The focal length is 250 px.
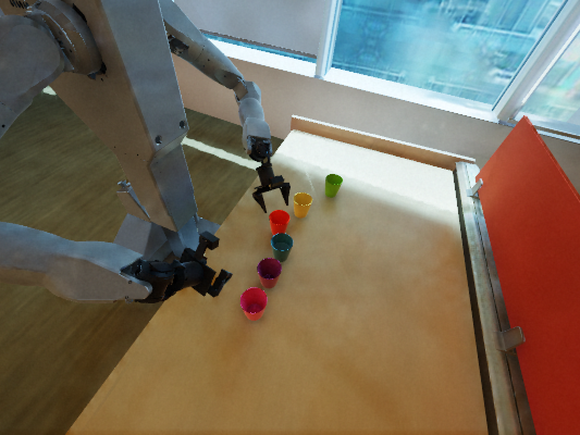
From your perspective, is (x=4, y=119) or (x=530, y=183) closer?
(x=4, y=119)

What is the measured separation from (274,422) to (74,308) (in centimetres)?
147.7

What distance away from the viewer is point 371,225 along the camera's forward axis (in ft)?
3.459

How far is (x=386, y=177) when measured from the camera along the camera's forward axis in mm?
1283

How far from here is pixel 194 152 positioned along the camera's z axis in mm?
2550

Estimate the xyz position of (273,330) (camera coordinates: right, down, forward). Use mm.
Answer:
(-47, 332, 745)

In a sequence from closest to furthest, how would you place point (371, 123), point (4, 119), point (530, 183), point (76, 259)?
point (76, 259), point (4, 119), point (530, 183), point (371, 123)

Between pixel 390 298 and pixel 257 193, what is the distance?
1.921 ft

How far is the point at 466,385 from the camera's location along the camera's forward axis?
68.6cm

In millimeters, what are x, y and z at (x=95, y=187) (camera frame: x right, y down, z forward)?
(-1639, -253, 2117)

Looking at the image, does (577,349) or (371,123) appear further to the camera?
(371,123)

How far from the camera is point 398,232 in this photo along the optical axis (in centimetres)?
104.1

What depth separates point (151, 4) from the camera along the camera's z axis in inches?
25.97

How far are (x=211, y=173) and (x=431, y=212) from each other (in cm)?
187.0

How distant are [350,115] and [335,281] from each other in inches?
75.59

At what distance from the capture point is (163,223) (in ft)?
3.885

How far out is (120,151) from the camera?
0.904 m
